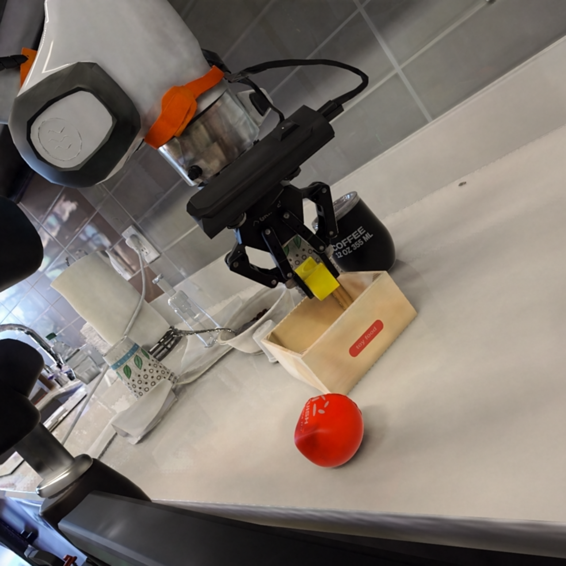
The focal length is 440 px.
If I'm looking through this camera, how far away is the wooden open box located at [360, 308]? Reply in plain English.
Depth: 0.455 metres.
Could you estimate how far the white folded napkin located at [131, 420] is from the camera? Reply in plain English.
Around 0.742 metres.
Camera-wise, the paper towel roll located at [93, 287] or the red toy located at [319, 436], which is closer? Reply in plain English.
The red toy is closest.
